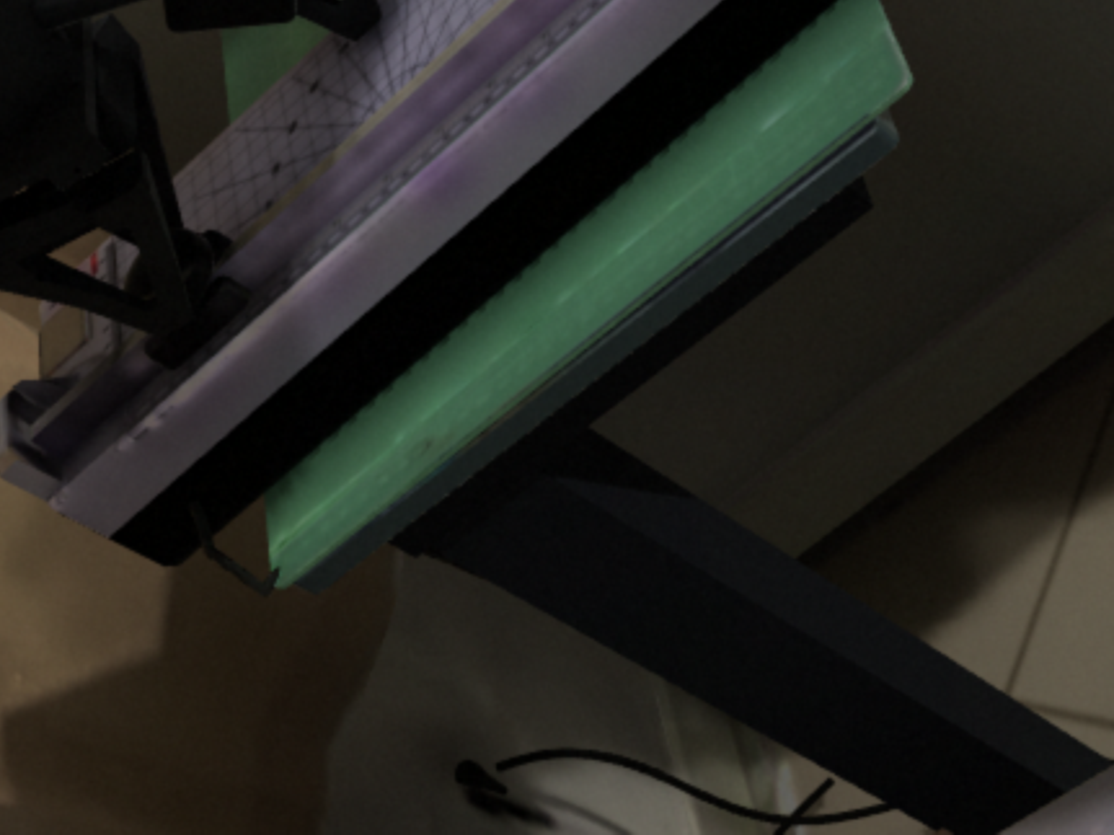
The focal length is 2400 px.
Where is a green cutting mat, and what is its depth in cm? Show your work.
Pixel: (637, 262)
Opposite edges: (271, 561), (891, 29)
Span in the image = sqrt((891 - 271)^2 + (561 - 29)^2) = 817 px
Physical span: about 30.4 cm
Distance = focal length * physical span / span in the image = 2400 * 30.4 / 817 = 89.3 cm
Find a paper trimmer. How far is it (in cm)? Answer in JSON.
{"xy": [631, 16], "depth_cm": 80.2}
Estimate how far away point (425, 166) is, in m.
0.824
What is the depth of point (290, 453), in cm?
89.6
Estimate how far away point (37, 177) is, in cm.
75.8
